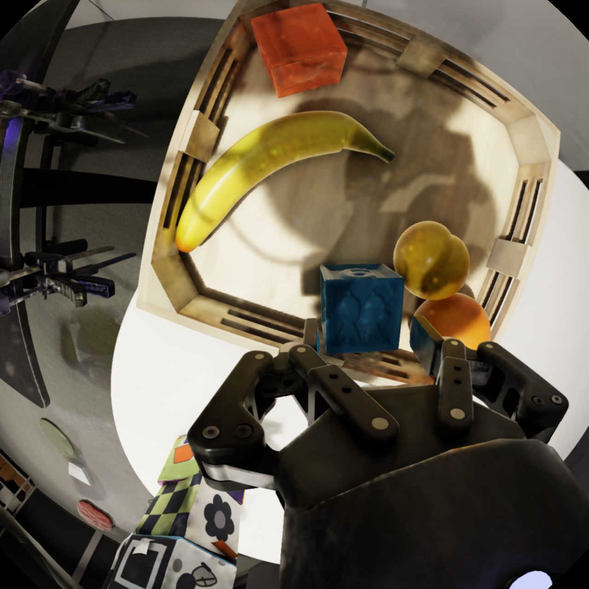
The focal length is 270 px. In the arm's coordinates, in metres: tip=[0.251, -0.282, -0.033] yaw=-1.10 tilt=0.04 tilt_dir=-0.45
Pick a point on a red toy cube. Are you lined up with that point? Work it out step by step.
Red toy cube: pixel (297, 51)
Where the gripper would land: (359, 319)
Gap right in the picture ≈ -0.034 m
Gap up in the picture ≈ 0.189 m
Picture right, in the arm's axes = (cos(yaw), sin(yaw)) = (cos(-1.10), sin(-1.10)) = (0.454, -0.891)
Picture up, in the arm's axes = (-sin(yaw), cos(yaw)) = (0.891, 0.454)
Move = gap right × picture right + gap up × picture up = -0.034 × (0.454, -0.891) + 0.189 × (0.891, 0.454) = (0.153, 0.116) m
Goal = tip + move = (0.251, -0.282) + (0.153, 0.116) = (0.404, -0.166) m
Length of the move = √(0.153² + 0.116²) = 0.192 m
Lined up (within 0.02 m)? 0.192 ≥ 0.02, so no
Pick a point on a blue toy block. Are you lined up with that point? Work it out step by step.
Blue toy block: pixel (352, 315)
Where the gripper would land: (359, 319)
Gap right in the picture ≈ -0.004 m
Gap up in the picture ≈ 0.005 m
Picture right, in the arm's axes = (cos(yaw), sin(yaw)) = (cos(-1.10), sin(-1.10)) = (0.454, -0.891)
Picture up, in the arm's axes = (-sin(yaw), cos(yaw)) = (0.891, 0.454)
Move = gap right × picture right + gap up × picture up = -0.004 × (0.454, -0.891) + 0.005 × (0.891, 0.454) = (0.003, 0.006) m
Goal = tip + move = (0.251, -0.282) + (0.003, 0.006) = (0.254, -0.276) m
Length of the move = √(0.003² + 0.006²) = 0.007 m
Lined up (within 0.02 m)? 0.007 < 0.02, so yes
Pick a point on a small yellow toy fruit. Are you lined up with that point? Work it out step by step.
Small yellow toy fruit: pixel (421, 259)
Where the gripper would land: (359, 319)
Gap right in the picture ≈ 0.043 m
Gap up in the picture ≈ 0.042 m
Picture right, in the arm's axes = (cos(yaw), sin(yaw)) = (cos(-1.10), sin(-1.10)) = (0.454, -0.891)
Picture up, in the arm's axes = (-sin(yaw), cos(yaw)) = (0.891, 0.454)
Move = gap right × picture right + gap up × picture up = 0.043 × (0.454, -0.891) + 0.042 × (0.891, 0.454) = (0.057, -0.019) m
Goal = tip + move = (0.251, -0.282) + (0.057, -0.019) = (0.308, -0.301) m
Length of the move = √(0.057² + (-0.019)²) = 0.060 m
Lined up (within 0.02 m)? 0.060 ≥ 0.02, so no
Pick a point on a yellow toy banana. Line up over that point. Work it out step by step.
Yellow toy banana: pixel (244, 169)
Where the gripper would land: (359, 319)
Gap right in the picture ≈ -0.075 m
Gap up in the picture ≈ 0.106 m
Picture right, in the arm's axes = (cos(yaw), sin(yaw)) = (cos(-1.10), sin(-1.10)) = (0.454, -0.891)
Picture up, in the arm's axes = (-sin(yaw), cos(yaw)) = (0.891, 0.454)
Move = gap right × picture right + gap up × picture up = -0.075 × (0.454, -0.891) + 0.106 × (0.891, 0.454) = (0.060, 0.115) m
Goal = tip + move = (0.251, -0.282) + (0.060, 0.115) = (0.311, -0.167) m
Length of the move = √(0.060² + 0.115²) = 0.130 m
Already lined up (within 0.02 m)? 0.130 ≥ 0.02, so no
